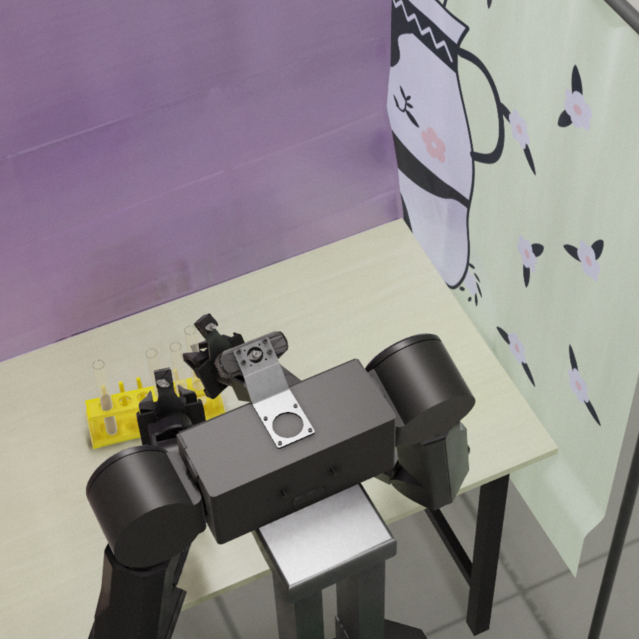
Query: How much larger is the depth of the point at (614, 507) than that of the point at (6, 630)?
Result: 0.95m.
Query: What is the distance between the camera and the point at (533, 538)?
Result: 3.29m.
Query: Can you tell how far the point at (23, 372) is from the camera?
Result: 2.71m.
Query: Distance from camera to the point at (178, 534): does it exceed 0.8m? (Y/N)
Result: Y.
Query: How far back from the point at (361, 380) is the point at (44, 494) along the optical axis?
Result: 0.61m.
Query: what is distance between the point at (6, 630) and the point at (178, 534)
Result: 0.64m.
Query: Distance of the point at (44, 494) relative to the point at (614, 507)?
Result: 1.39m.
